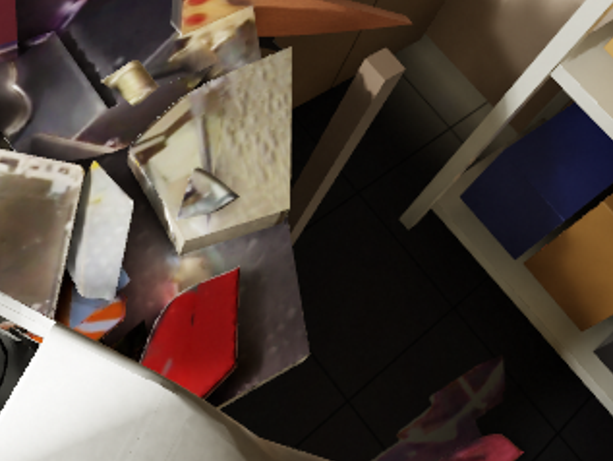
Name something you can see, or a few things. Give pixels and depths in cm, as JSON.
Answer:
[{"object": "beige box", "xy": [211, 128], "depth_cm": 72.1}]

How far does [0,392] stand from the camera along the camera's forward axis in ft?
1.20

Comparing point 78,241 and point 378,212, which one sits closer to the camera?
point 78,241

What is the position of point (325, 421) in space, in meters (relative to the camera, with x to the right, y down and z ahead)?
(0.034, 0.339, 1.361)

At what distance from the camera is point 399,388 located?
143.4cm

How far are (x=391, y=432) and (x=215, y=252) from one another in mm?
808

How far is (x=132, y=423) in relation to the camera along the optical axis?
34.3 centimetres

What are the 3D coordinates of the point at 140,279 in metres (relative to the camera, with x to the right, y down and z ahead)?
(-0.146, 0.043, 0.663)

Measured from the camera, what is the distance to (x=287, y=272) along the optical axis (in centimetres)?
71.0

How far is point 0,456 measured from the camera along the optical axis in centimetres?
33.4

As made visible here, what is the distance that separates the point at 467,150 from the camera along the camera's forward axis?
1.37 meters

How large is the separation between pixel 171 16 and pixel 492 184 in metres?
0.82

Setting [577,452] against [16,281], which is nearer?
[16,281]

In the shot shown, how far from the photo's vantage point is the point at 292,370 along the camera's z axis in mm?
1386

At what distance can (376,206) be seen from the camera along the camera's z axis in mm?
1609

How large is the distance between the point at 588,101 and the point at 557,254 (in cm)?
36.1

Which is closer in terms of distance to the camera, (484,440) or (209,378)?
(209,378)

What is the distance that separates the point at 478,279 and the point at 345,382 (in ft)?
1.27
